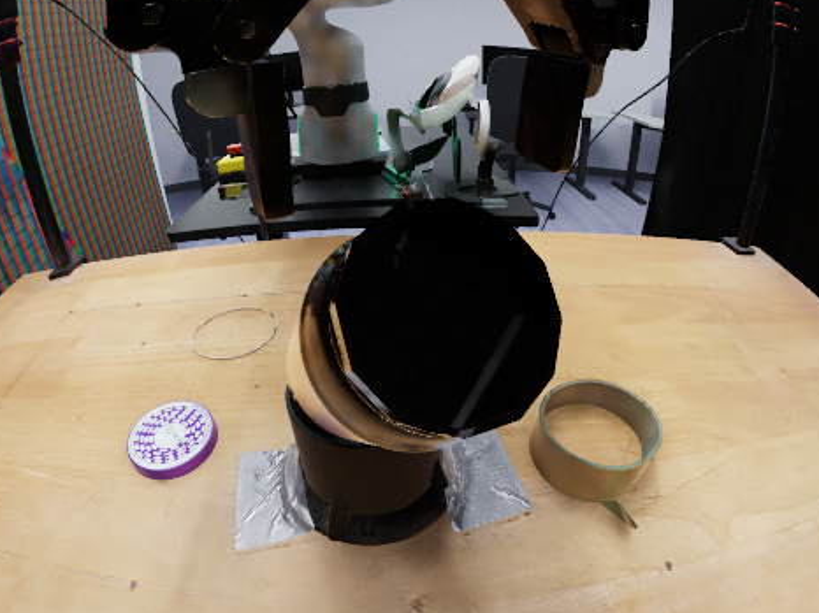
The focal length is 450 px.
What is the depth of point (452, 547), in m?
0.216
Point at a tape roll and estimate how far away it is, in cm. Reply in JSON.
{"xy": [603, 485], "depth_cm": 21.8}
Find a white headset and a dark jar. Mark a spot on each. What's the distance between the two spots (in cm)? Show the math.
White headset: pixel (452, 85), depth ≈ 56.3 cm
Dark jar: pixel (417, 311), depth ≈ 11.0 cm
Offset in the image plane ≈ 39.2 cm
Depth offset = 56.3 - 11.0 = 45.3 cm
Straight-line distance = √(offset in the image plane² + depth offset²) = √(39.2² + 45.3²) = 59.9 cm
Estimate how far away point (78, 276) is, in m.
0.520
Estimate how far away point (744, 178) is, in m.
0.560
